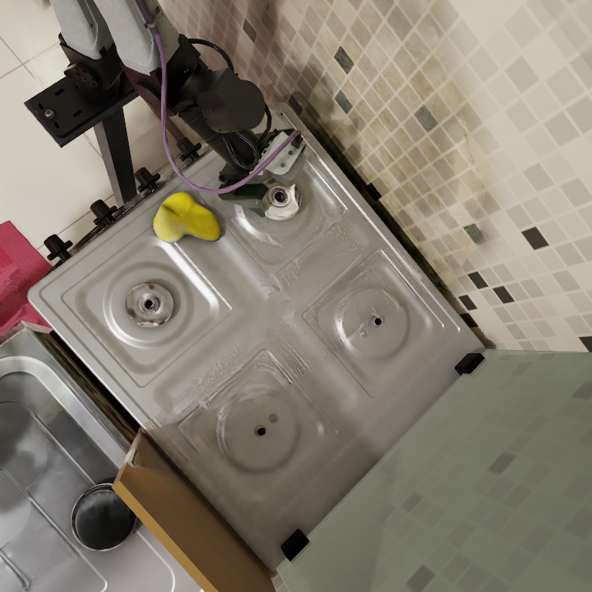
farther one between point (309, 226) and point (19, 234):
Point (19, 234).
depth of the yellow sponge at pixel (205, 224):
82.5 centimeters.
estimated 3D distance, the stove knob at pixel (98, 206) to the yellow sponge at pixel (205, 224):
17.1 centimeters.
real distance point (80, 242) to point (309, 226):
38.9 centimeters.
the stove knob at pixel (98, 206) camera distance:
83.4 centimeters.
